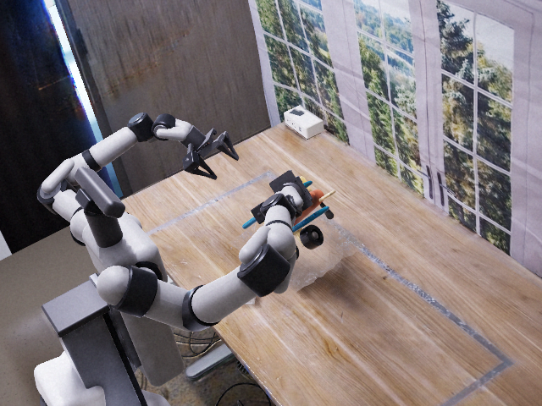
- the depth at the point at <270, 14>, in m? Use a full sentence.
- Along the camera's viewing axis, the point at <270, 14> is 2.67 m out.
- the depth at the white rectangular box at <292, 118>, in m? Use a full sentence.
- Along the camera's viewing axis, the white rectangular box at <292, 118> is 2.78 m out.
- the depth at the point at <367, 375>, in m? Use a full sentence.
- Along the camera's viewing axis, the point at <367, 375> is 1.95 m out.
